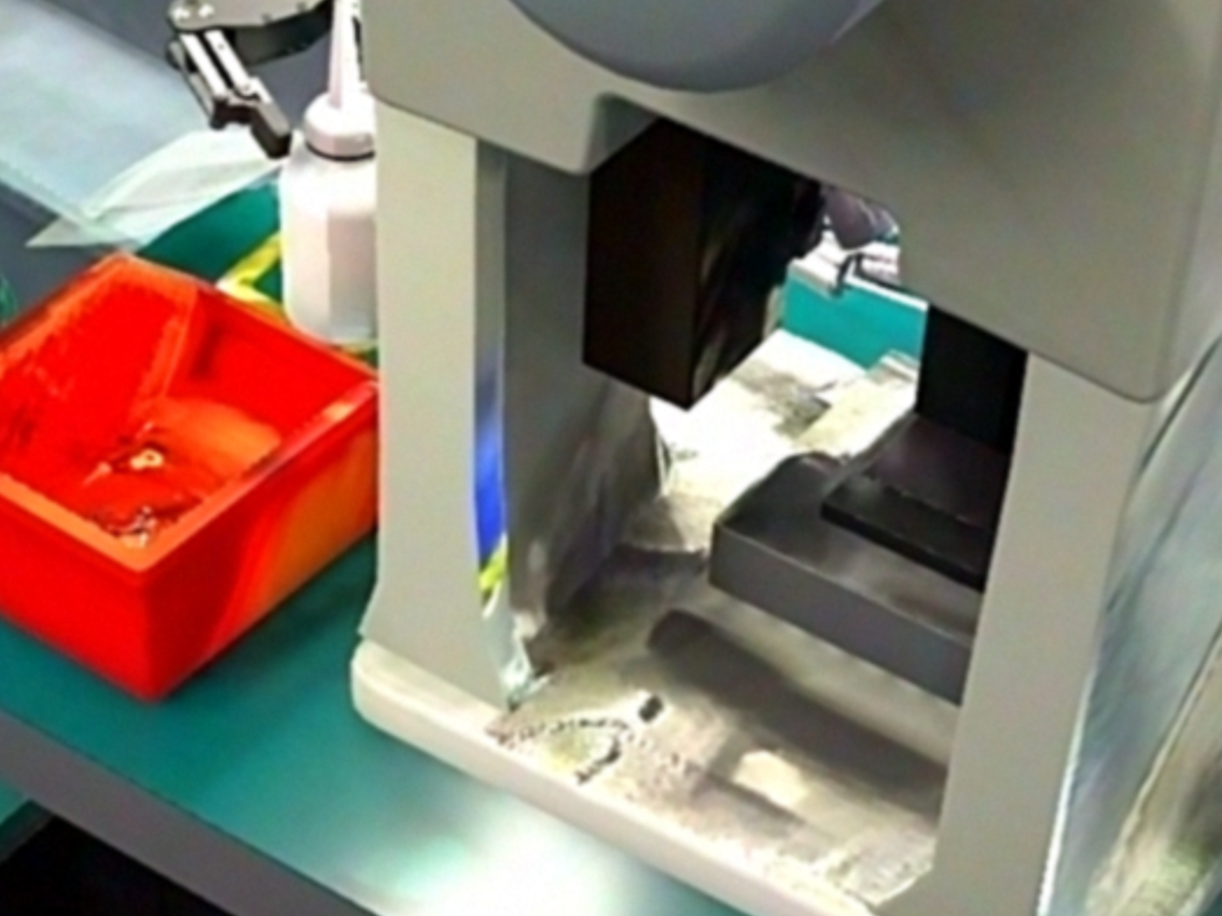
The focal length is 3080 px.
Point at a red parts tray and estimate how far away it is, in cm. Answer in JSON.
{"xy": [150, 398], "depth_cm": 127.5}
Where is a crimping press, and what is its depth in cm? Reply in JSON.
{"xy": [1148, 234], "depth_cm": 83.0}
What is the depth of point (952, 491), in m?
1.139
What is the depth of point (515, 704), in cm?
112.7
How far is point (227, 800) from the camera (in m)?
1.123
